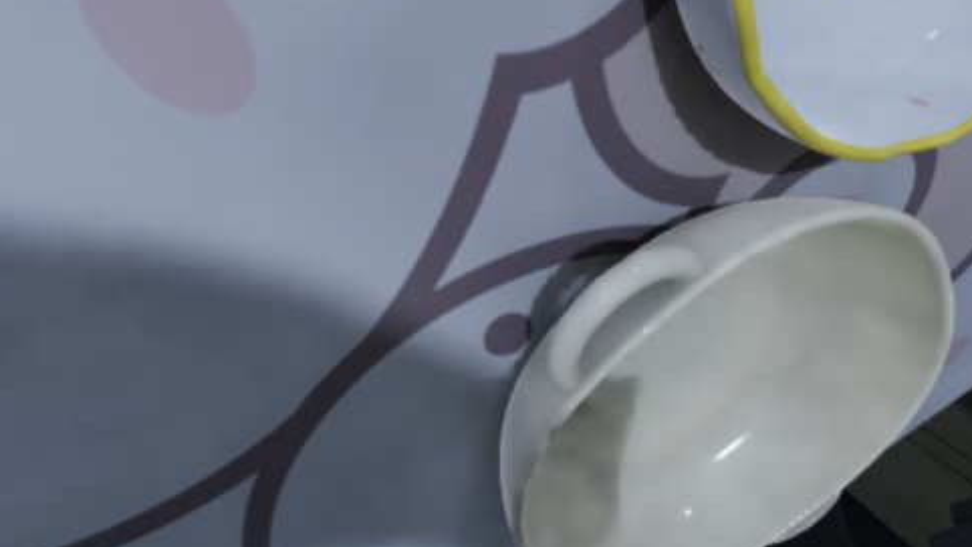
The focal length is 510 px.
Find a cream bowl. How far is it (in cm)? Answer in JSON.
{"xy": [656, 439], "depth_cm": 24.0}
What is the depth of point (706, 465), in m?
0.251
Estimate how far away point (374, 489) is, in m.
0.202
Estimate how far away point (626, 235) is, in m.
0.173
